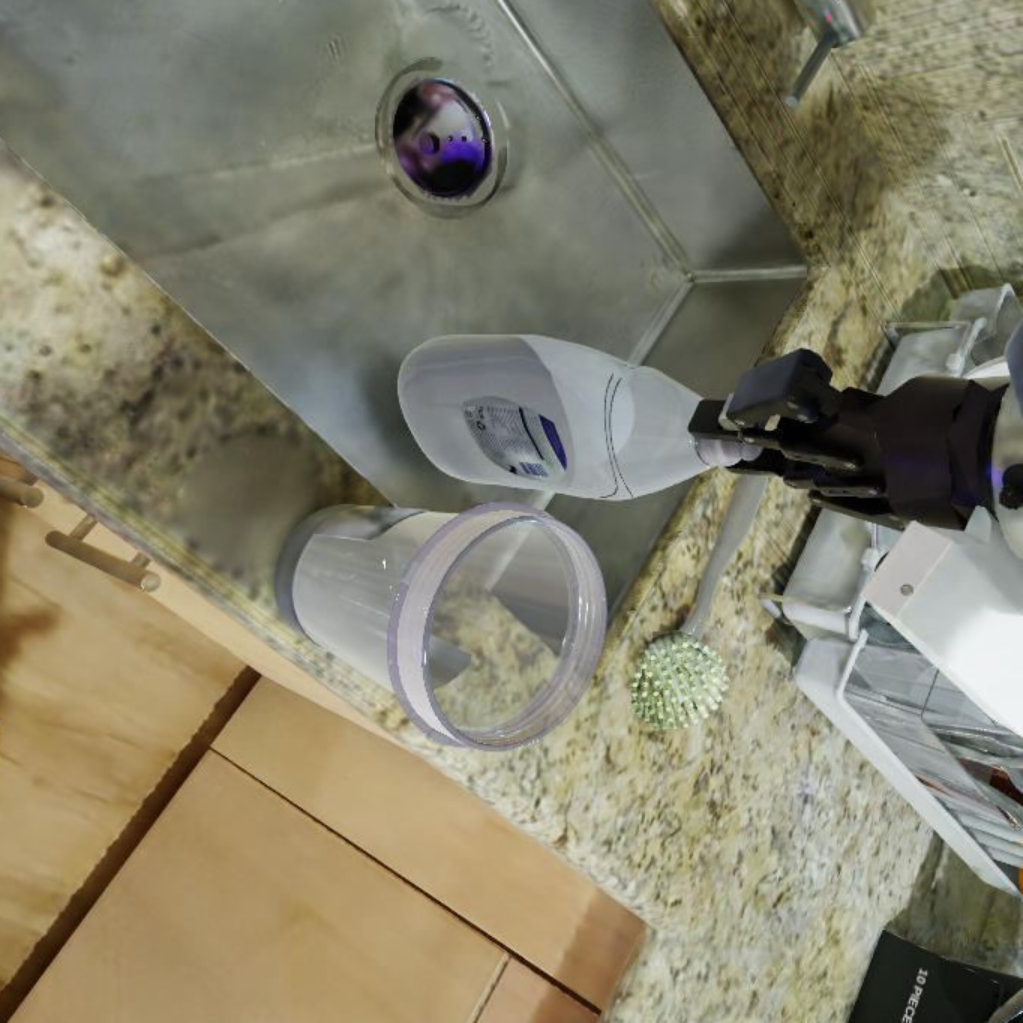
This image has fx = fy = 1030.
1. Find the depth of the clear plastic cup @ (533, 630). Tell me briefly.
The depth of the clear plastic cup @ (533, 630) is 48.8 centimetres.
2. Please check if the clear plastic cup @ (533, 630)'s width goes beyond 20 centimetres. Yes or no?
no
